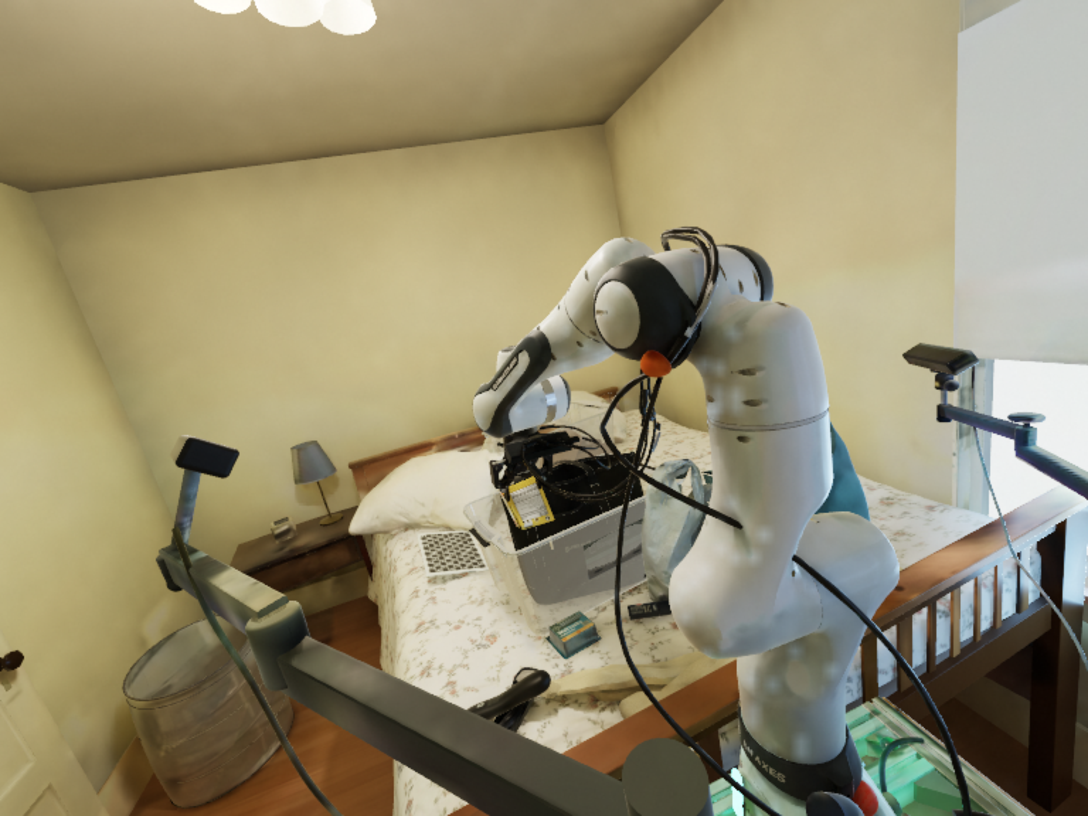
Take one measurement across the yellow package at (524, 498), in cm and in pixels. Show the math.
Real span ≈ 10.8 cm
Edge pixels: (517, 483), (538, 525)
Span in pixels = √((538 - 517)² + (525 - 483)²) = 47 px
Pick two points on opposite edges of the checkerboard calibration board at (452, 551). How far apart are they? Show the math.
Real span ≈ 19.6 cm
Edge pixels: (420, 555), (478, 549)
Span in pixels = √((478 - 420)² + (555 - 549)²) = 58 px
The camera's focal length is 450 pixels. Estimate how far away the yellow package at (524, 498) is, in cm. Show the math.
Depth = focal length × real span / span in pixels = 450 × 10.8 / 47 = 103.4 cm
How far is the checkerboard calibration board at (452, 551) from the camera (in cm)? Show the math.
Depth = focal length × real span / span in pixels = 450 × 19.6 / 58 = 152.1 cm
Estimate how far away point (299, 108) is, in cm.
183.1
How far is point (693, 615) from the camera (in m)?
0.447
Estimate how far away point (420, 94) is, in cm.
192.0
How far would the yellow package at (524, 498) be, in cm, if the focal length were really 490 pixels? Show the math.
Depth = focal length × real span / span in pixels = 490 × 10.8 / 47 = 112.6 cm
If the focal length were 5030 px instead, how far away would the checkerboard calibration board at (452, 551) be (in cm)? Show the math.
Depth = focal length × real span / span in pixels = 5030 × 19.6 / 58 = 1699.8 cm
